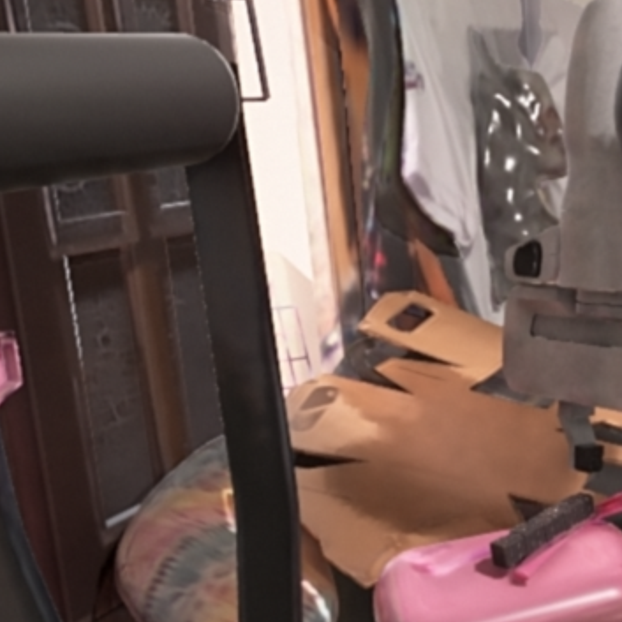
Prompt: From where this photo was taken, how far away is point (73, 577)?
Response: Roughly 79.6 cm.

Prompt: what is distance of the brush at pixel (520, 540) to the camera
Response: Approximately 62.7 cm.

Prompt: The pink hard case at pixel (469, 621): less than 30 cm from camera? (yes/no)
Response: No

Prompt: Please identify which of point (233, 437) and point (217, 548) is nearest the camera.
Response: Closer: point (233, 437)

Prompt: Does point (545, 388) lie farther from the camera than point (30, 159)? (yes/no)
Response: Yes

